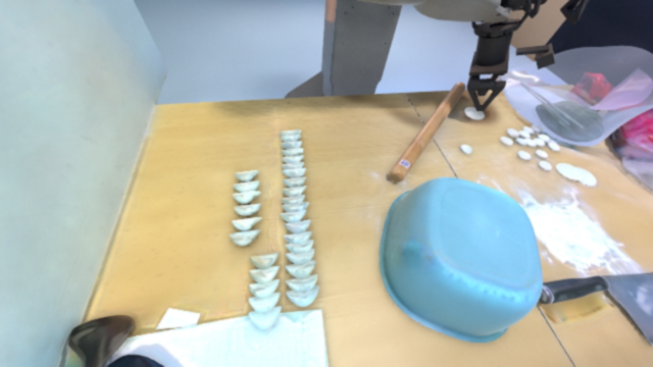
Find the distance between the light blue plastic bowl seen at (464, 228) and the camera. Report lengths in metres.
0.285 meters.

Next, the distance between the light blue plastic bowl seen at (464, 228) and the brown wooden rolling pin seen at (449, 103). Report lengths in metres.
0.387 meters.

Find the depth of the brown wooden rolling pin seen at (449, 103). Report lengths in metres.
0.551 meters.

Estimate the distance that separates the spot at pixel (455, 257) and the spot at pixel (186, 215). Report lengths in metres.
0.396 meters.

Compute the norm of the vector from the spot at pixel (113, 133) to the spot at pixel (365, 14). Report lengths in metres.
0.638 meters.

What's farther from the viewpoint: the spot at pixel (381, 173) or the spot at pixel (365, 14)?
The spot at pixel (365, 14).

